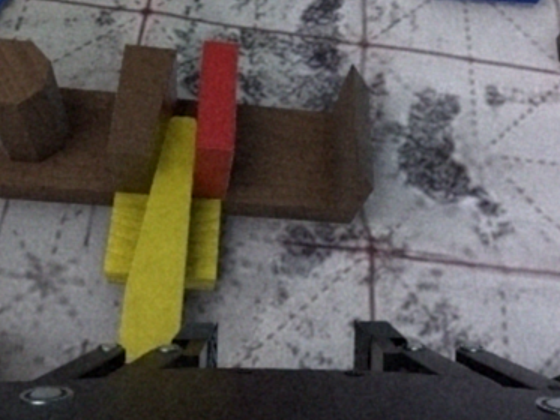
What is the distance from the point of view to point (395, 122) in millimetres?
261

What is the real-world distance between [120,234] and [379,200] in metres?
0.10

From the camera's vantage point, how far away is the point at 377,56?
0.901ft

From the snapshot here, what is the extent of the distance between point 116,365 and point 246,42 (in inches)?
7.46

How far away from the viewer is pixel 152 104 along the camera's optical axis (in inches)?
7.61

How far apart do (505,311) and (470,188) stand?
0.05 m

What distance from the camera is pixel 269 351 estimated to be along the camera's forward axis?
0.21m

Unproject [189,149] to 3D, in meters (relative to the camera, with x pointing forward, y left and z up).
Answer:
(0.205, 0.031, 0.021)

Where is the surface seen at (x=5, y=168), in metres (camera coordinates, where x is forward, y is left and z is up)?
(0.209, 0.096, 0.015)

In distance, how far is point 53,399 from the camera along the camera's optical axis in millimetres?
69

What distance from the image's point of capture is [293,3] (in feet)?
0.92

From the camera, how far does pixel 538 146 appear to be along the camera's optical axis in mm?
269

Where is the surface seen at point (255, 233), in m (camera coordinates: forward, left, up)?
(0.231, 0.009, -0.009)

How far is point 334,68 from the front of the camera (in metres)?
0.27

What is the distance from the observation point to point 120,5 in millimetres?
265
